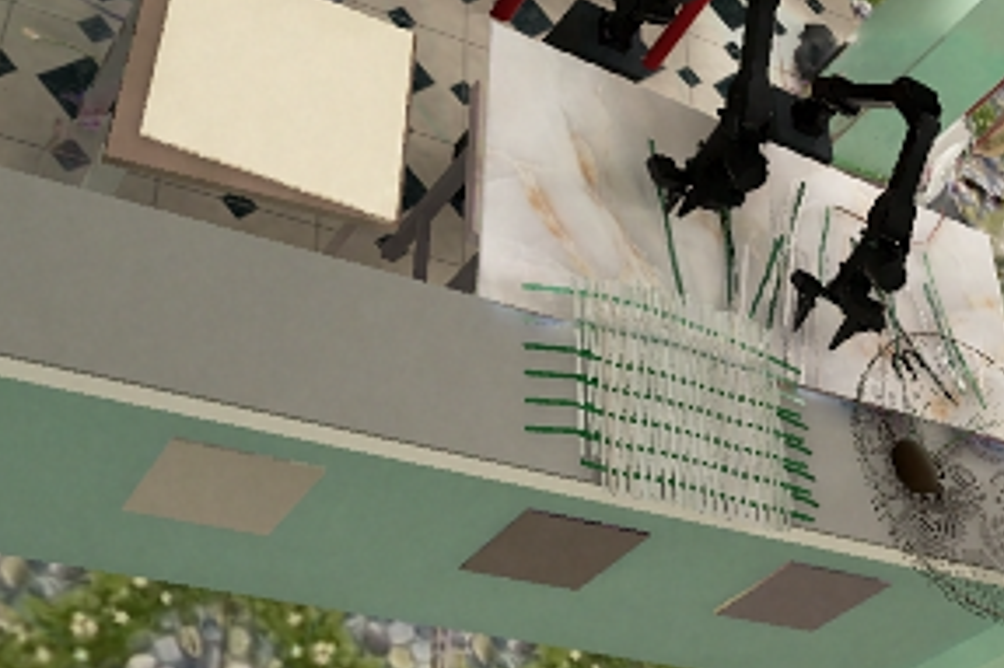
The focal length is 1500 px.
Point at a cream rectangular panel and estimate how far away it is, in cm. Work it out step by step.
Location: (274, 82)
Opposite edges: (161, 39), (405, 123)
Size in the image = √((405 − 161)² + (123 − 39)²) = 258 px
Actual size ≈ 40.0 cm
Distance = focal length × actual size / size in the image = 1500 × 40.0 / 258 = 232.6 cm
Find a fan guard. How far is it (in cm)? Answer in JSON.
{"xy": [914, 477], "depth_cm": 244.5}
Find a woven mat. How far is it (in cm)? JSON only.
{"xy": [757, 491], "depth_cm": 224.7}
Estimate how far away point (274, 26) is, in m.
2.428
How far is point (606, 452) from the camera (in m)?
2.130
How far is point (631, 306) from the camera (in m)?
2.316
